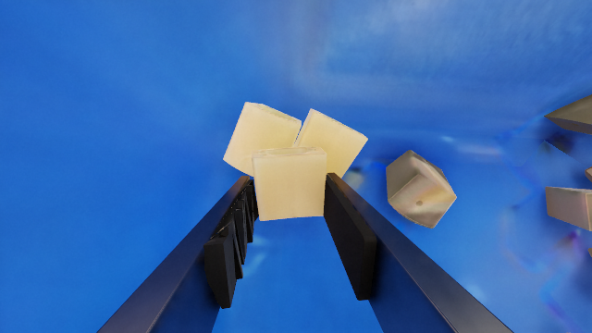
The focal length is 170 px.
Point [43, 78] appears at a camera distance of 63 millimetres.
Point [515, 305] is at a depth of 125 millimetres.
From where the picture was taken, point [289, 249] is about 128 millimetres away.
Point [327, 252] lies at roughly 129 millimetres from the camera.
